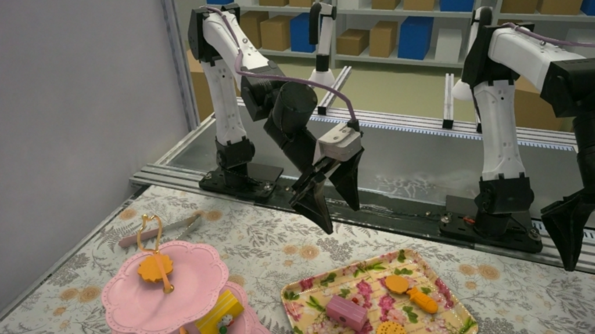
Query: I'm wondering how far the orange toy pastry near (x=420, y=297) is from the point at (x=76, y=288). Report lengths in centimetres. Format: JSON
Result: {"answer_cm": 66.7}
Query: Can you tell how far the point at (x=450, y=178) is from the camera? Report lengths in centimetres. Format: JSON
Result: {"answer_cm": 103.1}
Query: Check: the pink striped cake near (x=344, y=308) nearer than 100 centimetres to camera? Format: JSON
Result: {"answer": true}
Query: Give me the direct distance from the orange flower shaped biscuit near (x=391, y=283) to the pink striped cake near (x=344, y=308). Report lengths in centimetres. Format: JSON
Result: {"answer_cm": 11.6}
